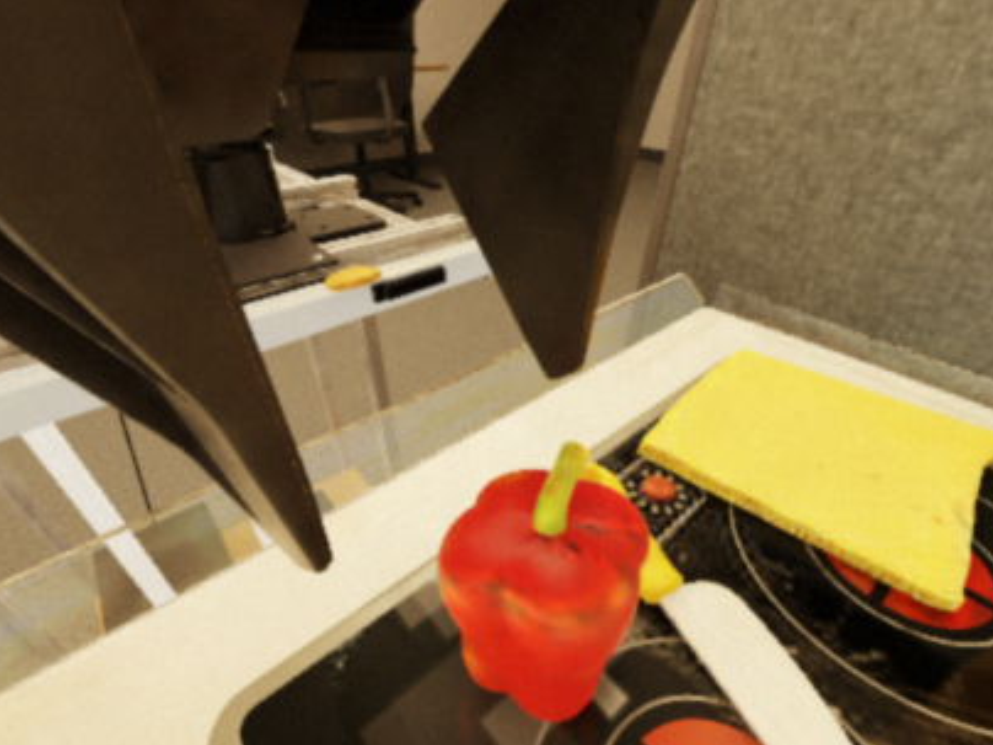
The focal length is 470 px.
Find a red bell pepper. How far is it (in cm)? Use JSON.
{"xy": [546, 618], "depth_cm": 9.2}
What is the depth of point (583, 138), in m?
0.10
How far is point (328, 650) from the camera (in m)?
0.14
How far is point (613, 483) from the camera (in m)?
0.17
